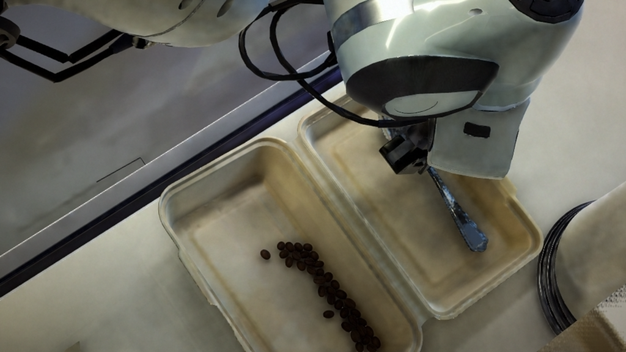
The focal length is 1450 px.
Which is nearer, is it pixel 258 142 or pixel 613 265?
pixel 613 265

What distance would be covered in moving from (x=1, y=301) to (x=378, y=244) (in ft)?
1.09

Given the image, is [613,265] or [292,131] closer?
[613,265]

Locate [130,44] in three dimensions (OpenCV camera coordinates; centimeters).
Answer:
(-11.4, -8.2, 90.4)

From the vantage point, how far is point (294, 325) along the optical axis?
1269mm

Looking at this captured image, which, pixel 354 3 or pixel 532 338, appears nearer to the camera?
pixel 354 3

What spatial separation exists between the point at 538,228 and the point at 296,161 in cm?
23.4

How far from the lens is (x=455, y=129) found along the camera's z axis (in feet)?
3.68

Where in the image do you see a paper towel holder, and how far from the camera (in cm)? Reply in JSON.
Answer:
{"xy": [553, 242], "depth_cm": 134.7}

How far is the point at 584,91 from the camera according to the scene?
1424mm

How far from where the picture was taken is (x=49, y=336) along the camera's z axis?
1.24 m

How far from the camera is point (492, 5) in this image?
100.5cm

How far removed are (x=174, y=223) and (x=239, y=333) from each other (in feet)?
0.41

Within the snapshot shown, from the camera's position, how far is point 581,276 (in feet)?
4.15

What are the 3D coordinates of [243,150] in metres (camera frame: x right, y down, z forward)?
(-0.062, -0.023, 1.279)

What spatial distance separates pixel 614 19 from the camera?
145.7 cm

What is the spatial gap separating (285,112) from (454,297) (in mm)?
250

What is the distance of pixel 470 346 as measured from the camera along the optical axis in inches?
51.88

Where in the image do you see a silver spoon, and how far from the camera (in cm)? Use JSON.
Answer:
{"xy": [464, 227], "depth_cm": 133.2}
